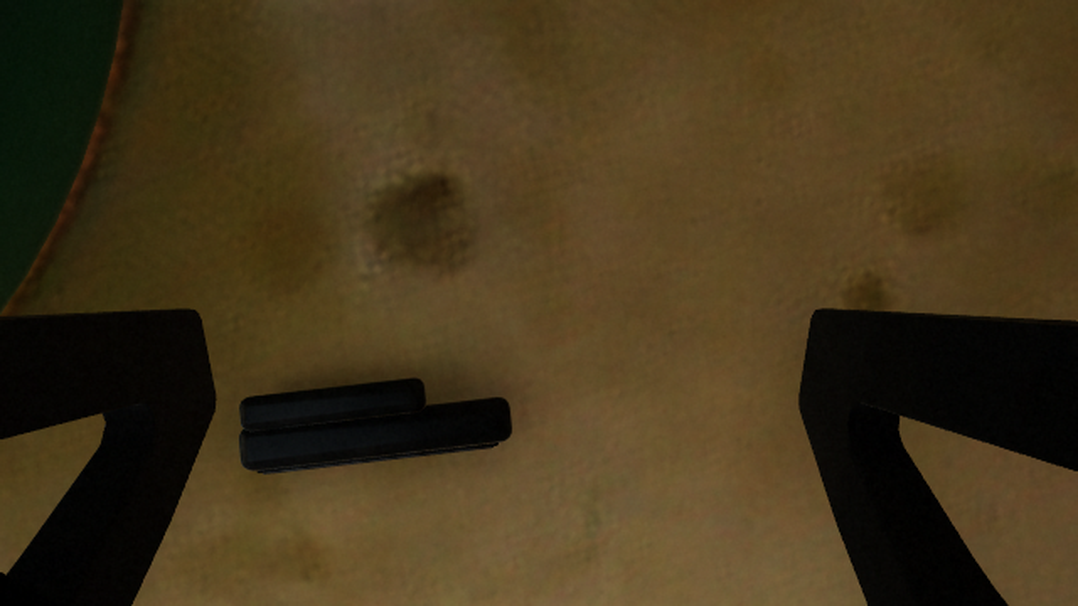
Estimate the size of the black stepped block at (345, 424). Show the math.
True size ≈ 4.7 cm
Opposite edges: (239, 437), (510, 406)
Size in the image = sqrt((510 - 239)^2 + (437 - 406)^2) = 273 px
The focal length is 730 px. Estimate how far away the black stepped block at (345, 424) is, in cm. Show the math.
Depth = focal length * true size / size in the image = 730 * 4.7 / 273 = 12.6 cm
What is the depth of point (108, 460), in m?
0.080
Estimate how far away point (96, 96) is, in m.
0.126
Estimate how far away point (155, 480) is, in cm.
8.2
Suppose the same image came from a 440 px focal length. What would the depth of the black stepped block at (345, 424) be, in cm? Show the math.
Depth = focal length * true size / size in the image = 440 * 4.7 / 273 = 7.6 cm
